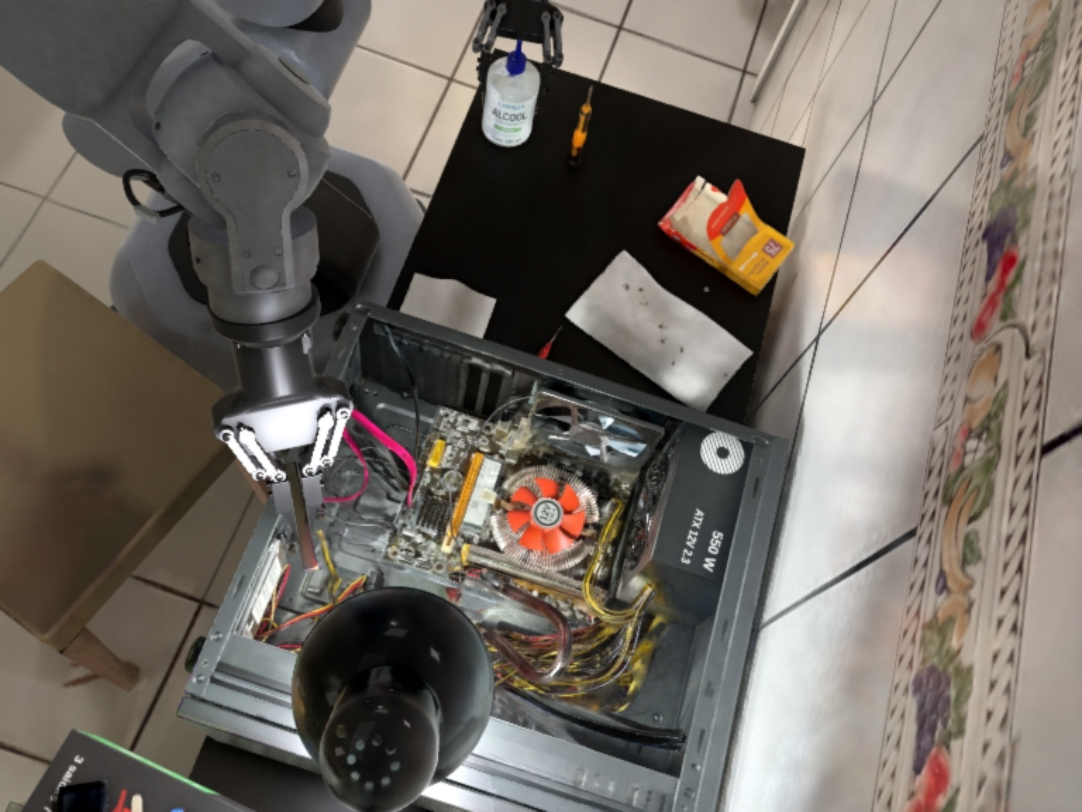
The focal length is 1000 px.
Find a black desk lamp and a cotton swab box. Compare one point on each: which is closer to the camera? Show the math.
Black desk lamp: pixel (431, 690), depth ≈ 53.9 cm
Cotton swab box: pixel (702, 223), depth ≈ 120.5 cm
Depths: 53.9 < 120.5
Closer: black desk lamp
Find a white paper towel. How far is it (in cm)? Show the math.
Position in the image: (675, 353)
Opposite edges: (593, 282), (724, 386)
Size in pixels = √((724 - 593)² + (386 - 282)²) = 167 px
Real size ≈ 19.1 cm
Distance = focal length · real size / size in pixels = 1000 · 19.1 / 167 = 114.4 cm
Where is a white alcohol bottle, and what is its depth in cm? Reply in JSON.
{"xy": [503, 90], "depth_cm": 112.6}
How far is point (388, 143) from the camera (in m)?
2.125
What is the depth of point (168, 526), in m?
1.350
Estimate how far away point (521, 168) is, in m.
1.201
